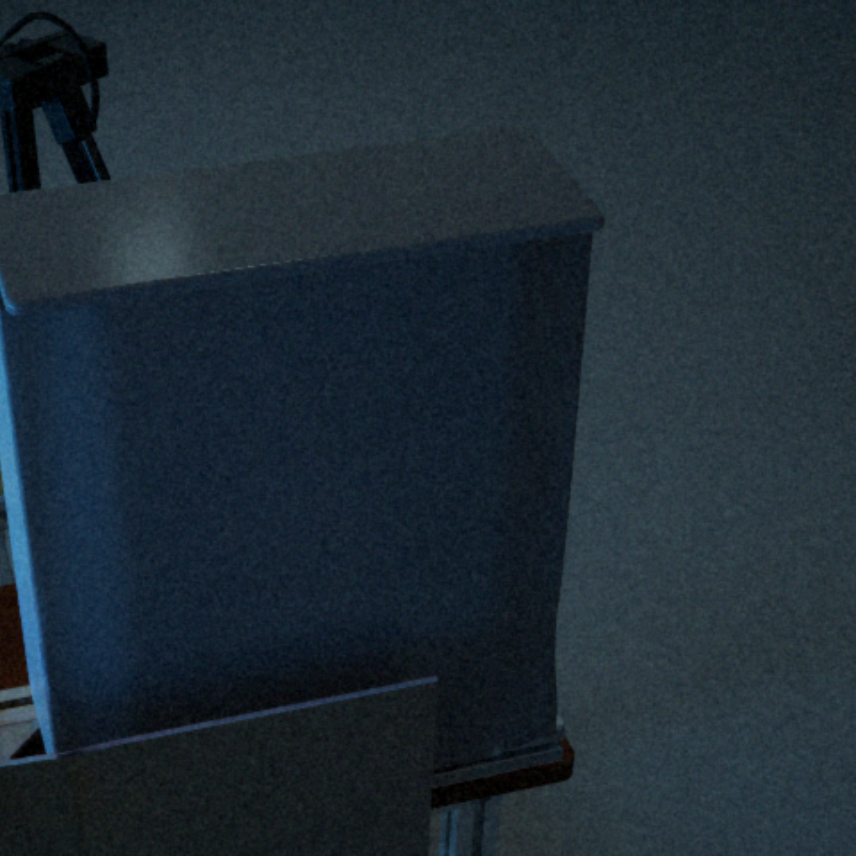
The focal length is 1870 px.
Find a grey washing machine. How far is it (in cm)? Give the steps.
Pixel: (329, 416)
Edges: (7, 509), (575, 434)
Size in pixels = sqrt((575 - 7)^2 + (509 - 434)^2) = 573 px
Actual size ≈ 39.0 cm
Distance from the camera = focal length * actual size / size in pixels = 1870 * 39.0 / 573 = 127.3 cm
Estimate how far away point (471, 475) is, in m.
1.272
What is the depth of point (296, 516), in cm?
124.7
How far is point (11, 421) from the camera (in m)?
1.158
